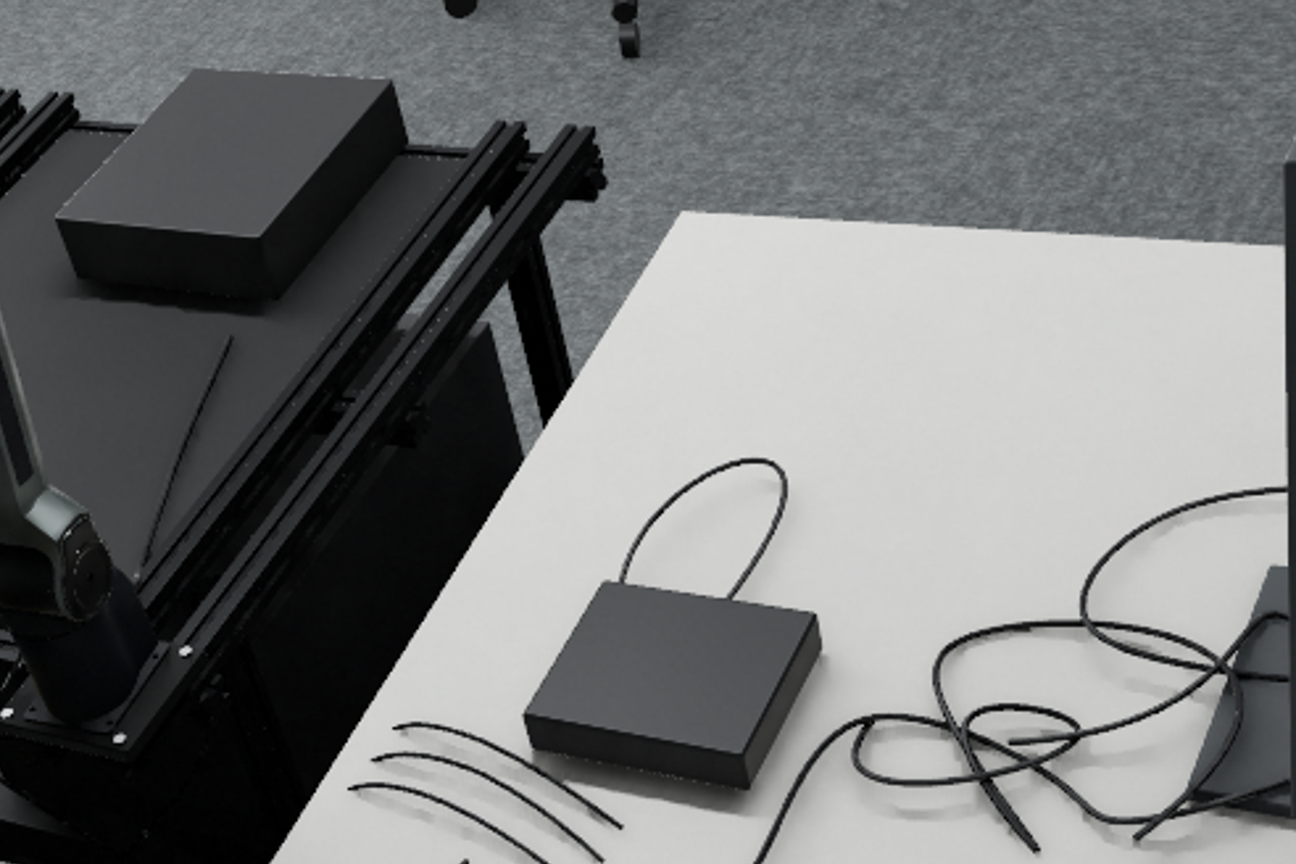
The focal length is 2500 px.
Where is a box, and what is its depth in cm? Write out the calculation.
Location: (148, 217)
Edges: (92, 175), (368, 190)
Apparent size = sqrt((368 - 92)**2 + (190 - 175)**2) = 276 px
True size ~ 26.1 cm
Distance = focal length * true size / apparent size = 2500 * 26.1 / 276 = 236.4 cm
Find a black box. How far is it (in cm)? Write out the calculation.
Location: (678, 717)
Edges: (556, 659), (792, 704)
Apparent size = sqrt((792 - 556)**2 + (704 - 659)**2) = 240 px
True size ~ 16.4 cm
Distance = focal length * true size / apparent size = 2500 * 16.4 / 240 = 170.8 cm
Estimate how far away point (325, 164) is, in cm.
226.9
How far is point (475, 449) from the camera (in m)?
2.519
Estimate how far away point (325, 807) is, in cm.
172.0
